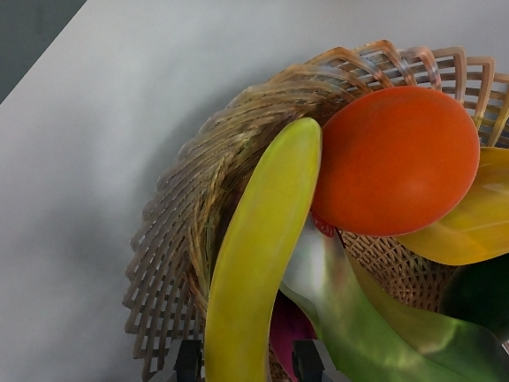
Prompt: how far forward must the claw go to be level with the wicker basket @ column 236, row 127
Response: 1.1 centimeters

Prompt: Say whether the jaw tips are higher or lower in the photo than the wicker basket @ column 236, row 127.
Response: lower

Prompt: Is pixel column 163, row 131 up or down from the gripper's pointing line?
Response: up

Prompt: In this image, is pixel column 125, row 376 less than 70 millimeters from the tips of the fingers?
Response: no

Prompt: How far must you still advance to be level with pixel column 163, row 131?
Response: 5.0 centimeters

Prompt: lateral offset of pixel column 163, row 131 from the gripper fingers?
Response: left: 5.5 centimeters

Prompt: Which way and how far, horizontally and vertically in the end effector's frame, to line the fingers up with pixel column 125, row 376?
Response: left: 9.8 centimeters, then down: 8.0 centimeters

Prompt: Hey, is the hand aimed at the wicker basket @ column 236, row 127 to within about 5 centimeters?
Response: no

